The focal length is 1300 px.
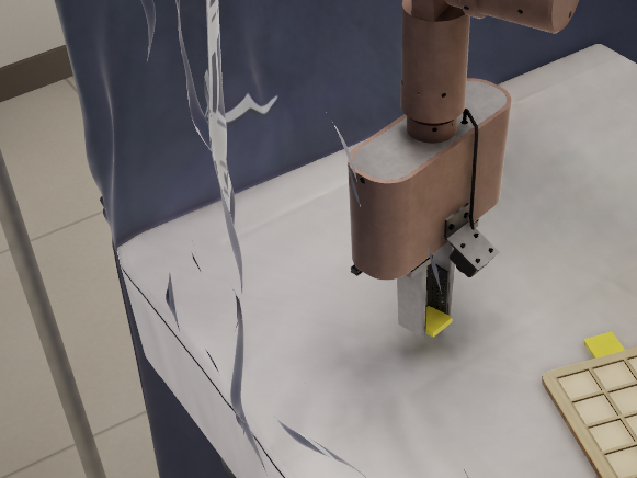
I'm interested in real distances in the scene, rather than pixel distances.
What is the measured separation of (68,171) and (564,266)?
1.812 metres

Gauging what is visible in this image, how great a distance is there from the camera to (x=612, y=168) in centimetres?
125.9

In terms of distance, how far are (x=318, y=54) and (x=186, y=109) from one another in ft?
0.528

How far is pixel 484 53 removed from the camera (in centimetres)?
138.3

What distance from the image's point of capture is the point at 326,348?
110.1 cm

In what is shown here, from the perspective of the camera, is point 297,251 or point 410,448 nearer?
point 410,448

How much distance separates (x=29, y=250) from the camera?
1300 mm

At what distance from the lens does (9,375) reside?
7.449 feet

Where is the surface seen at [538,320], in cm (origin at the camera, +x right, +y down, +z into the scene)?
(18.6, 6.9, 109.5)

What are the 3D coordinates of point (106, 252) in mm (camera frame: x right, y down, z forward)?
(-413, 27, 2530)

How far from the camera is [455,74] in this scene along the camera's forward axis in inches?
35.41

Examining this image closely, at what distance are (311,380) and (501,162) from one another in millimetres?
238

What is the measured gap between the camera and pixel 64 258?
2.533m

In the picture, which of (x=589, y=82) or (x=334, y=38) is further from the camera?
(x=589, y=82)

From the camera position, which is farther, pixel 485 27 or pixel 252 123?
pixel 485 27

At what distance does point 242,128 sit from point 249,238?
107 millimetres

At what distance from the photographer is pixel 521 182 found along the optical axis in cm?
125.9
